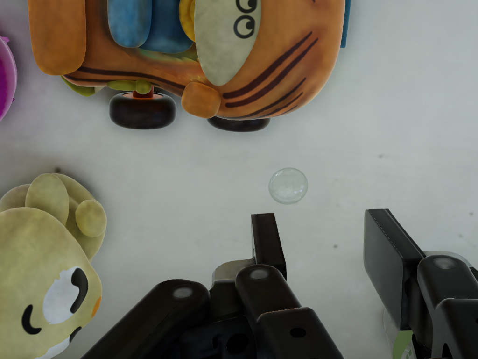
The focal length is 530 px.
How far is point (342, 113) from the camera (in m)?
0.252
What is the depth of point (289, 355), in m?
0.091
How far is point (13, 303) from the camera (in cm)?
17.0
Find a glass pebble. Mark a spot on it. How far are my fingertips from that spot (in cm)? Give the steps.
Where the fingertips would meet: at (318, 239), depth ≈ 17.3 cm
Glass pebble: at (288, 179), depth ≈ 25.4 cm
Forward = object depth − fingertip depth = 25.4 − 17.3 = 8.1 cm
Right of the fingertips ≈ -0.2 cm
Down from the fingertips ≈ -2.0 cm
Distance = √(forward² + right² + down²) = √(8.1² + (-0.2)² + (-2.0)²) = 8.3 cm
